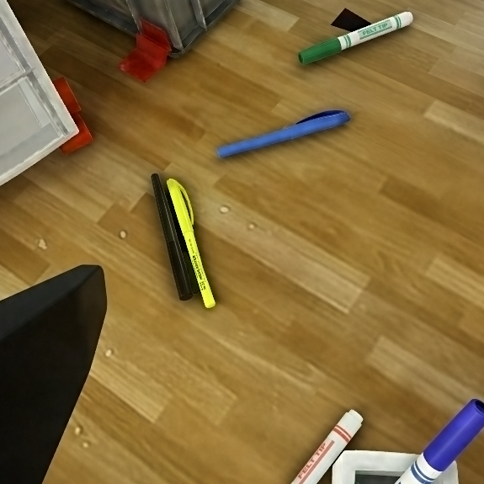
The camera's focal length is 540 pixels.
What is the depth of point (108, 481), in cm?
40.4
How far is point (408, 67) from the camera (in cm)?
58.3
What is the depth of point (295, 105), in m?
0.565
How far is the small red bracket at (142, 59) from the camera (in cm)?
56.9
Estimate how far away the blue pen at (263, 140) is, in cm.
54.0
